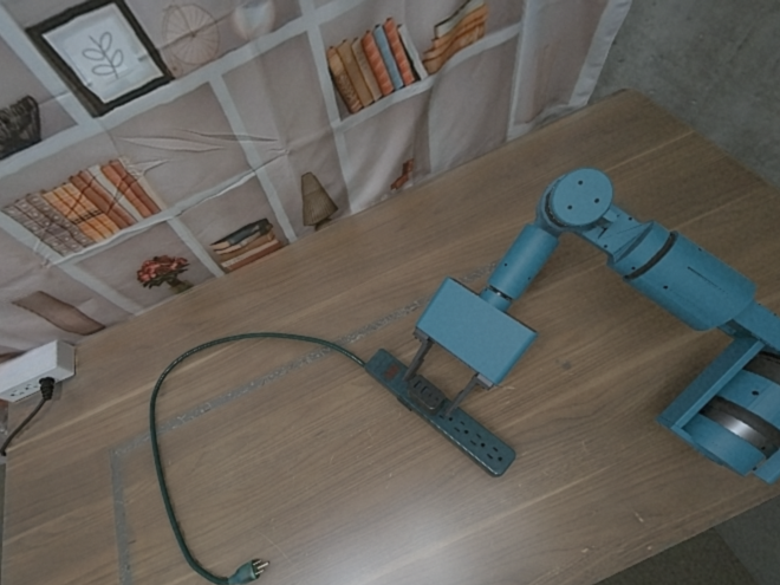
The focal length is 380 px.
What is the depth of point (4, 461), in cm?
89.9
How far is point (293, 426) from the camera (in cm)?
63.8
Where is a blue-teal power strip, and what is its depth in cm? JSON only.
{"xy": [485, 448], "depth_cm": 53.7}
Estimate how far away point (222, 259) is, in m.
0.767
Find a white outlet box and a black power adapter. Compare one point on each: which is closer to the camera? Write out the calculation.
White outlet box: pixel (56, 361), depth ≈ 73.1 cm
Black power adapter: pixel (434, 398), depth ≈ 53.7 cm
Comparison: 53.7 < 73.1
Closer to the camera: black power adapter
